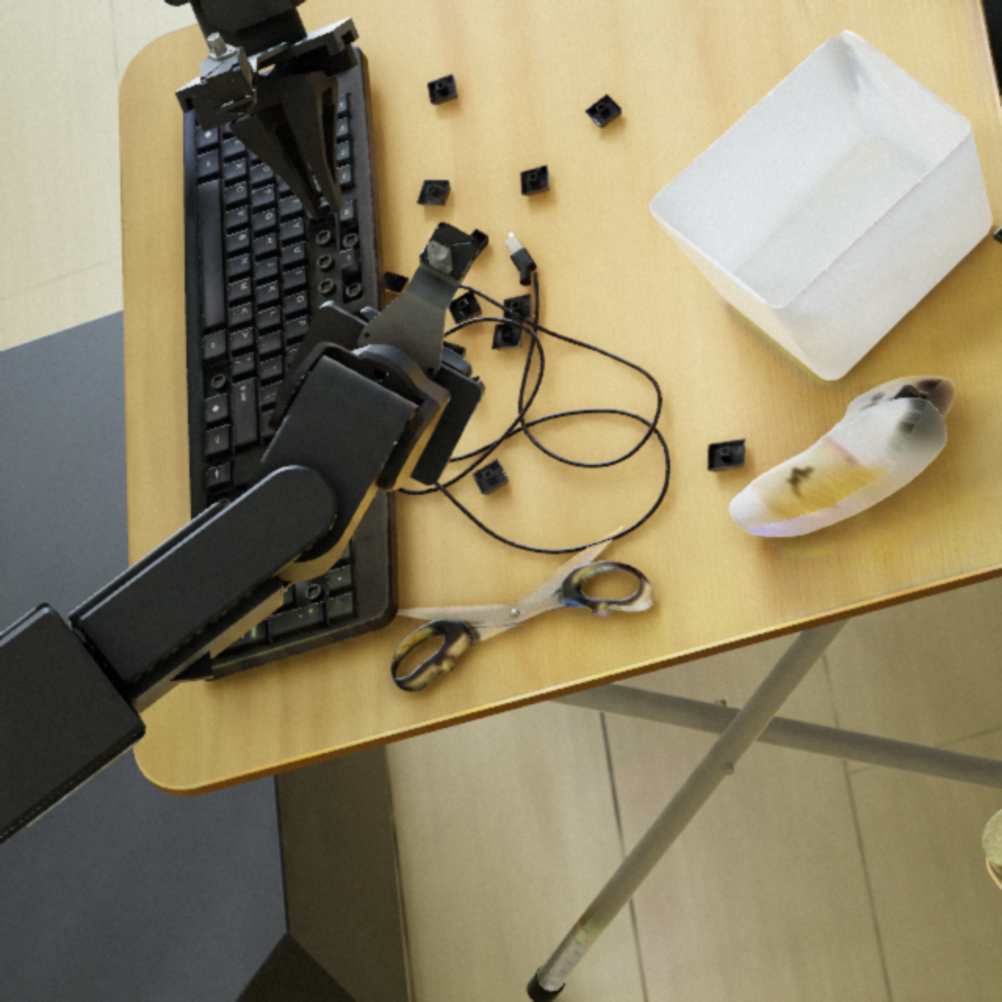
[request] Confirm or deny: the white plastic box is wider than 0.3 ft. Yes or no?
[reply] Yes
[request] Camera-to-white game controller range in feet?
[reply] Close to 7.4 ft.
[request] how far apart the white plastic box at (846, 235) and the white game controller at (841, 462)
Give it in feet.
[reply] Best guess: 0.6 ft.
[request] How far back from the lens is the black cable at (520, 415) in feet?
[reply] It's 7.9 ft away.
[request] Where along the depth axis is the keycap at (731, 454), counting from the camera in feet?
[reply] 7.6 ft or so.
[request] The white plastic box — depth in feet?
[reply] I'd estimate 7.8 ft.
